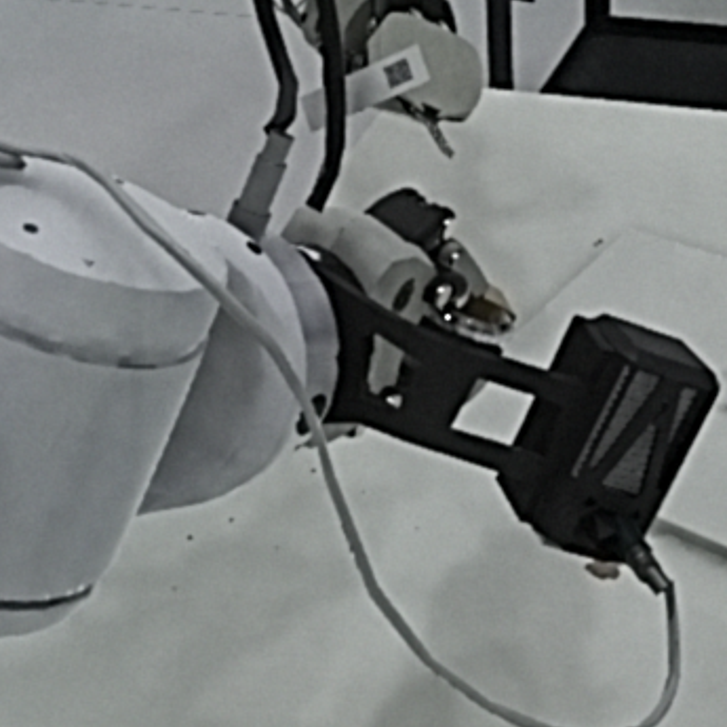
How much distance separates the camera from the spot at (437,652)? 60.6 cm
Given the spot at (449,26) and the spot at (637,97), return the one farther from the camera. the spot at (637,97)
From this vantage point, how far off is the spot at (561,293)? 78.4 cm
